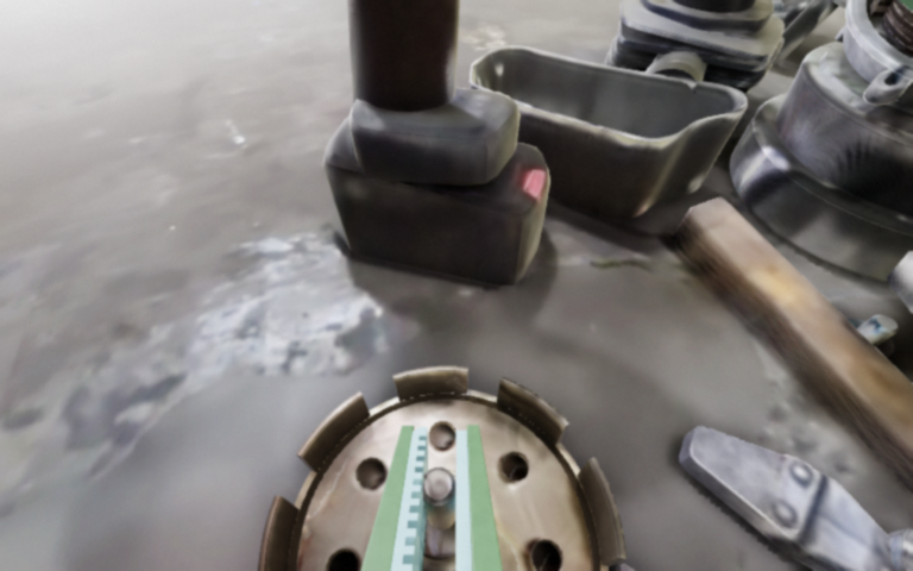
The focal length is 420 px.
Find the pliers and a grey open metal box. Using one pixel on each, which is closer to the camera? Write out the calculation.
Pliers: pixel (716, 459), depth ≈ 18.7 cm
Grey open metal box: pixel (611, 148), depth ≈ 26.6 cm
Depths: 18.7 < 26.6
Closer to the camera: pliers
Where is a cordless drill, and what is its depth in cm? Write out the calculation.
Pixel: (439, 201)
Edge pixels: (422, 268), (458, 25)
Apparent span = √((458 - 422)² + (268 - 25)²) = 246 px
True span ≈ 13.4 cm
Distance from the camera = focal length · true span / apparent span = 420 · 13.4 / 246 = 22.9 cm
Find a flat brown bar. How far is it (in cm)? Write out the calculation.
Pixel: (798, 305)
Edge pixels: (788, 363), (841, 312)
Apparent span = √((841 - 788)² + (363 - 312)²) = 74 px
True span ≈ 3.9 cm
Distance from the camera = focal length · true span / apparent span = 420 · 3.9 / 74 = 22.1 cm
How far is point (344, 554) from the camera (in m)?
0.170
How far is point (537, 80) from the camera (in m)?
0.345
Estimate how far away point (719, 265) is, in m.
0.259
